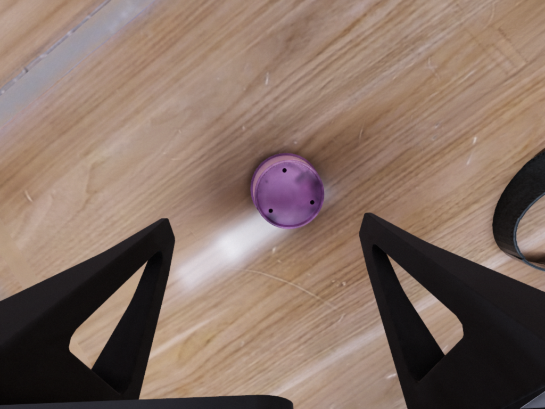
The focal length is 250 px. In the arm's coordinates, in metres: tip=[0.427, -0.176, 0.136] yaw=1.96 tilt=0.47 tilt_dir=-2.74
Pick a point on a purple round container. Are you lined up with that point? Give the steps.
Purple round container: at (301, 190)
Spot straight below the gripper: (267, 203)
Error right in the picture: about 0.024 m
Error up in the picture: about 0.009 m
Picture right, in the arm's axes = (cos(yaw), sin(yaw)) = (cos(1.96), sin(1.96)) = (-0.379, 0.925)
Picture up, in the arm's axes = (-sin(yaw), cos(yaw)) = (-0.925, -0.379)
Move = error right * picture right + error up * picture up = 0.024 * (-0.379, 0.925) + 0.009 * (-0.925, -0.379) = (-0.017, 0.019) m
New position = tip + move = (0.427, -0.176) + (-0.017, 0.019) = (0.410, -0.157) m
Distance to move = sqrt((-0.017)^2 + 0.019^2) = 0.025 m
Lined up (within 0.02 m)? 0.025 >= 0.02, so no
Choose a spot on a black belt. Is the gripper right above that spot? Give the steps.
Black belt: at (517, 189)
Spot straight below the gripper: (267, 203)
Error right in the picture: about 0.211 m
Error up in the picture: about 0.001 m
Picture right, in the arm's axes = (cos(yaw), sin(yaw)) = (cos(1.96), sin(1.96)) = (-0.379, 0.925)
Picture up, in the arm's axes = (-sin(yaw), cos(yaw)) = (-0.925, -0.379)
Move = error right * picture right + error up * picture up = 0.211 * (-0.379, 0.925) + 0.001 * (-0.925, -0.379) = (-0.081, 0.195) m
New position = tip + move = (0.427, -0.176) + (-0.081, 0.195) = (0.346, 0.019) m
Distance to move = sqrt((-0.081)^2 + 0.195^2) = 0.211 m
Lined up (within 0.02 m)? 0.211 >= 0.02, so no
